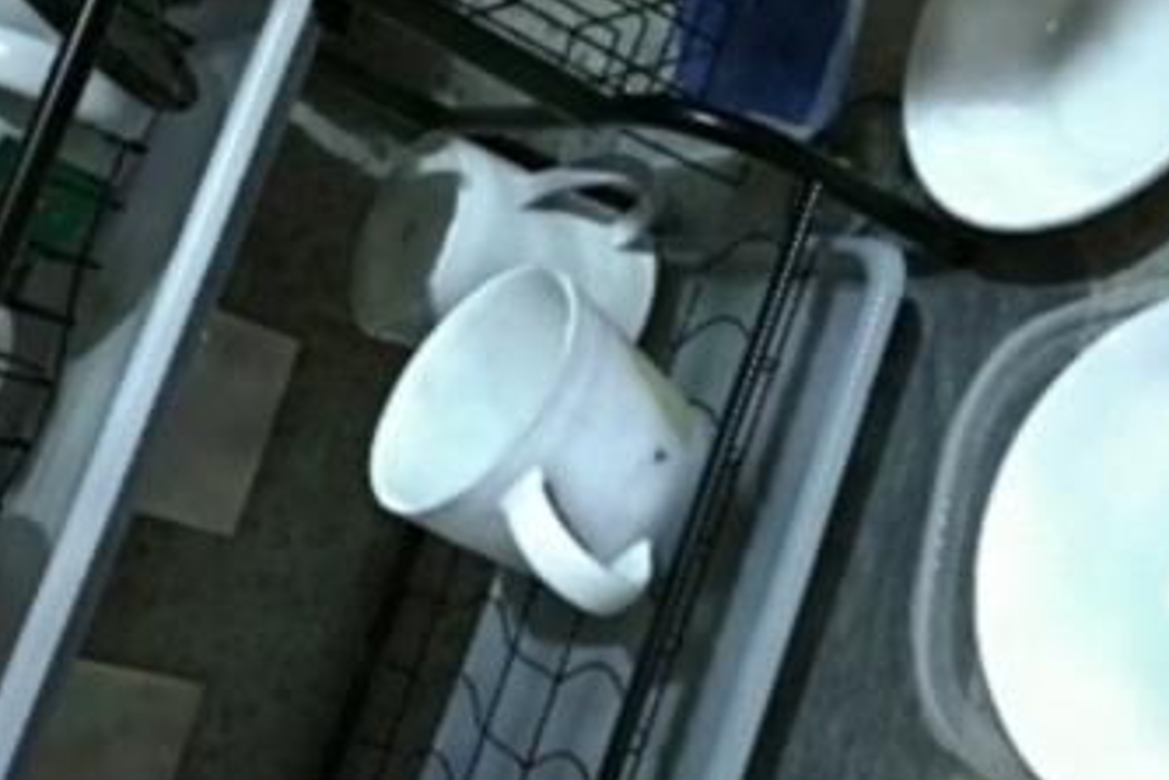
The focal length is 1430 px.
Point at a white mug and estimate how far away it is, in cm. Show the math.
Position in the image: (533, 435)
Opposite edges: (490, 558), (612, 321)
Span in the image = √((612 − 490)² + (558 − 321)²) = 267 px
Actual span ≈ 9.7 cm
Distance = focal length × actual span / span in the image = 1430 × 9.7 / 267 = 52.0 cm
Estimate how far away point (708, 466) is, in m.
0.52
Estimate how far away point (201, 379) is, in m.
0.67
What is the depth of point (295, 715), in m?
0.71
